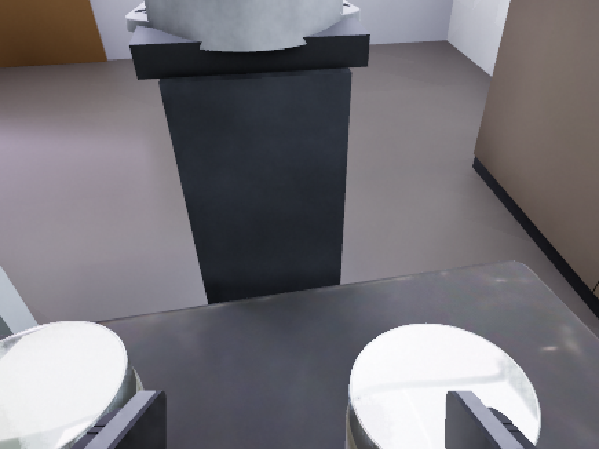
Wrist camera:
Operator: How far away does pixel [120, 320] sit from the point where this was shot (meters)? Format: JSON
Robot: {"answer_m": 0.397}
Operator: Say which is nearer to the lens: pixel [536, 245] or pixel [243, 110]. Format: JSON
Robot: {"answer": "pixel [243, 110]"}
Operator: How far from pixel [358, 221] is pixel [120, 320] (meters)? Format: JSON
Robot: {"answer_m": 1.340}
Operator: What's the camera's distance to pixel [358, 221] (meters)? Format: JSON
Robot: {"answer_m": 1.679}
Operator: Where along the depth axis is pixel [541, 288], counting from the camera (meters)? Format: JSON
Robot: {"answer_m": 0.403}
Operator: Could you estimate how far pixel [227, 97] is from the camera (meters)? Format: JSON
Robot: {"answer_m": 0.337}
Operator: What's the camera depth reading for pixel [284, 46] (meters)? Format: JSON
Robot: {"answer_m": 0.322}
